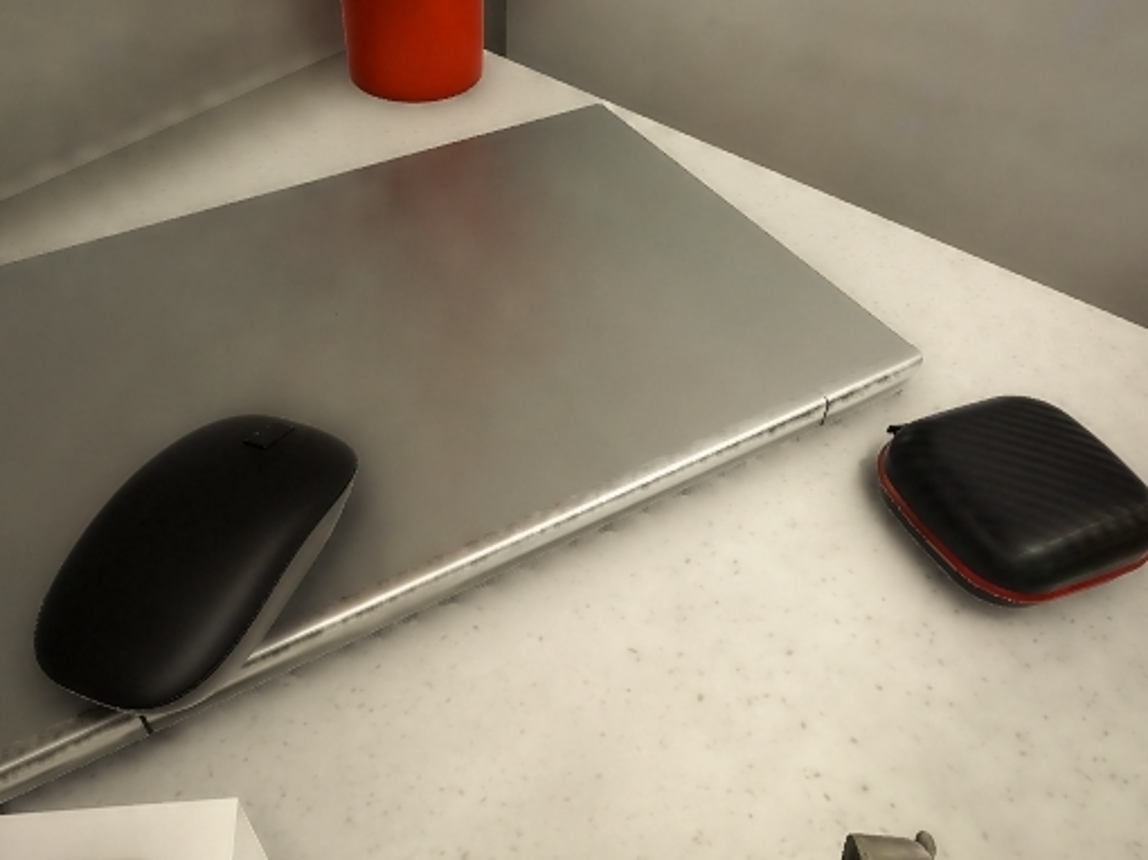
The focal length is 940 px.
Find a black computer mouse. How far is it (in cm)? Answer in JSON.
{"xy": [210, 572], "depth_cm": 25.4}
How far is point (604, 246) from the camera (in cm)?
41.0
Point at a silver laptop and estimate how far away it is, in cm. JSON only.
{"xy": [424, 334], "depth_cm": 36.8}
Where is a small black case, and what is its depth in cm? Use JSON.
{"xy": [1034, 509], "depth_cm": 29.7}
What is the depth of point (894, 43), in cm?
48.2
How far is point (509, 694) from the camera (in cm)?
28.5
